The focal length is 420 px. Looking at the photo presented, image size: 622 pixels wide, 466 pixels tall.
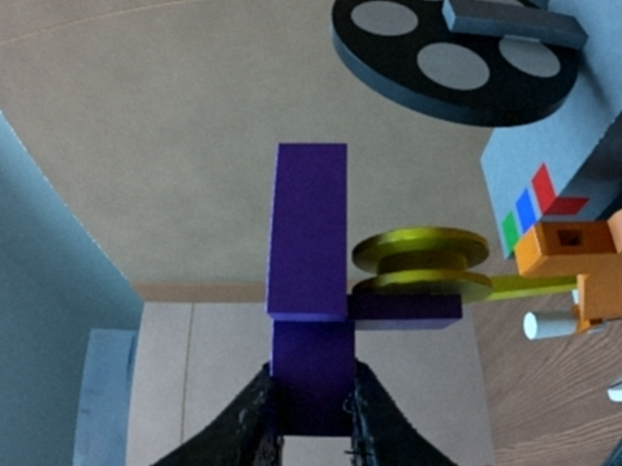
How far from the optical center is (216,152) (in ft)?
1.84

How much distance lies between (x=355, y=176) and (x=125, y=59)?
0.36 m

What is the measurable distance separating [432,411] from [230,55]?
0.77 m

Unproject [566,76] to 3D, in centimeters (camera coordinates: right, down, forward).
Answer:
(9.6, -6.1, 13.0)

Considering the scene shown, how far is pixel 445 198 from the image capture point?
0.65m

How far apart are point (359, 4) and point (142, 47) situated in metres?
0.35

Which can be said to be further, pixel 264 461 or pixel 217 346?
pixel 217 346

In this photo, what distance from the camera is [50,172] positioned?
58.1 cm

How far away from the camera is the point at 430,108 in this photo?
12.7cm

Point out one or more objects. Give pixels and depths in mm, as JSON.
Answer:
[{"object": "purple branching block", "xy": [314, 332], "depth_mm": 87}, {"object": "pin", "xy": [552, 323], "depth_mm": 221}]

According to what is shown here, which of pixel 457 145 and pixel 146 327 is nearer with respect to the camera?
pixel 457 145

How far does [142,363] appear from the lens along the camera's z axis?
88.4cm

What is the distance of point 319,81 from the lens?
46.0 centimetres

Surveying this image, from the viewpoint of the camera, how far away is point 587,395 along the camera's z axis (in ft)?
1.42

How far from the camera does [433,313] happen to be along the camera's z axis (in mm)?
85

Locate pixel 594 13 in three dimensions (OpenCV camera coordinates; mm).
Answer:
(113, -92, 125)

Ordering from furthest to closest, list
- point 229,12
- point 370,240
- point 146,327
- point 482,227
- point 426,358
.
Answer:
point 146,327, point 426,358, point 482,227, point 229,12, point 370,240

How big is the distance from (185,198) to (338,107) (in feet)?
0.98
